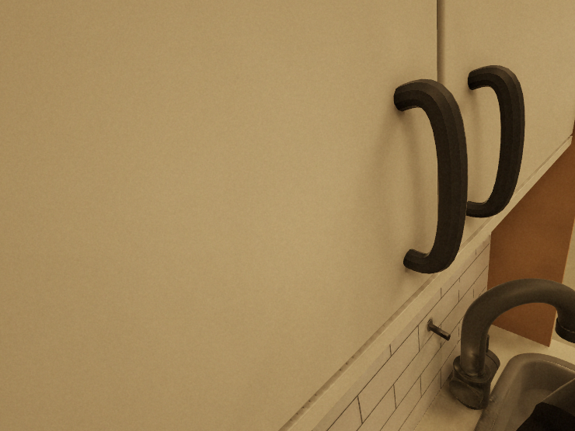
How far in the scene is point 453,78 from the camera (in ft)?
0.319

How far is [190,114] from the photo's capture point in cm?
4.4

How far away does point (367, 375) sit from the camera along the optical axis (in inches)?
8.66

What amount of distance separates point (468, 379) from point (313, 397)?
1.075 feet

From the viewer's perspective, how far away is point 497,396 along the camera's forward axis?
31.8 centimetres

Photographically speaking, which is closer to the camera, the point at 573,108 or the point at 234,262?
the point at 234,262

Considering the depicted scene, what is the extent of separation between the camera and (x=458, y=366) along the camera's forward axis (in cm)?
31.6

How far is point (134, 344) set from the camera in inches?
1.73

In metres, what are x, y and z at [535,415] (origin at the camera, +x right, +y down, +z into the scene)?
(0.109, 0.088, 0.114)

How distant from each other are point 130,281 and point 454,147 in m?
0.081

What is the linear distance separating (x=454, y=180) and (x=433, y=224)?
0.039 metres

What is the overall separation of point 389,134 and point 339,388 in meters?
0.082

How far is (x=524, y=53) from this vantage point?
141 mm

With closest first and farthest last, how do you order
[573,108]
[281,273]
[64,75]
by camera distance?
[64,75]
[281,273]
[573,108]

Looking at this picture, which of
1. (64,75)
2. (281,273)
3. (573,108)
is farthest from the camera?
(573,108)

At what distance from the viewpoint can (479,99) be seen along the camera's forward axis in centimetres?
11.5

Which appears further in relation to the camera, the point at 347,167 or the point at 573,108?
the point at 573,108

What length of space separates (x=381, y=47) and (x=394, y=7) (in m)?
0.012

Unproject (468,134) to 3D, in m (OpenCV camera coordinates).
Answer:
(0.079, -0.035, 0.113)

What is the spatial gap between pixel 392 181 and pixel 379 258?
26 mm

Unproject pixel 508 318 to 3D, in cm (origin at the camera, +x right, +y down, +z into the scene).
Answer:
(33.5, 15.7, 39.3)

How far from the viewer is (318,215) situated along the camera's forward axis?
6.6cm

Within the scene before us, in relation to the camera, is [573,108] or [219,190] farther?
[573,108]
